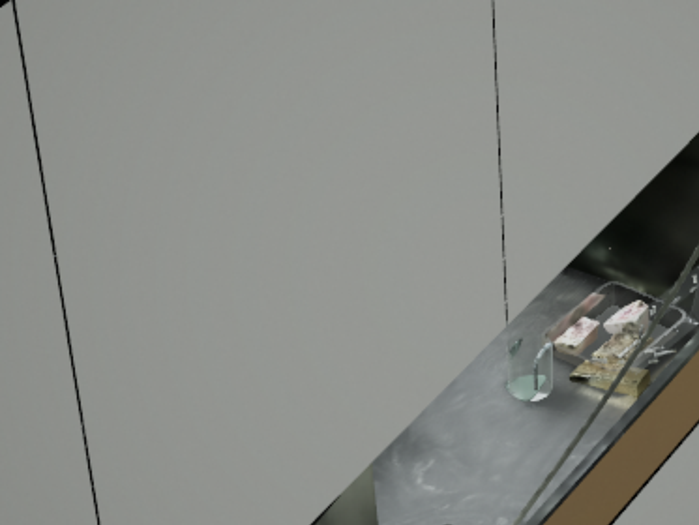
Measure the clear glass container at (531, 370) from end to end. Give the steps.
True size ≈ 10.7 cm
Opposite edges: (529, 332), (529, 400)
Size in the image = 400 - 332 = 68 px
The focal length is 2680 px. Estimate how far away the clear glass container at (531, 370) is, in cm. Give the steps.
Depth = focal length · true size / size in the image = 2680 · 10.7 / 68 = 421.7 cm
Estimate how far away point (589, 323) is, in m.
4.286
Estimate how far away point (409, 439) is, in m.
4.110
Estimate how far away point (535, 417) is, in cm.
414.2
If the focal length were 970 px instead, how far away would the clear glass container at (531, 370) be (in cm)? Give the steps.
Depth = focal length · true size / size in the image = 970 · 10.7 / 68 = 152.6 cm
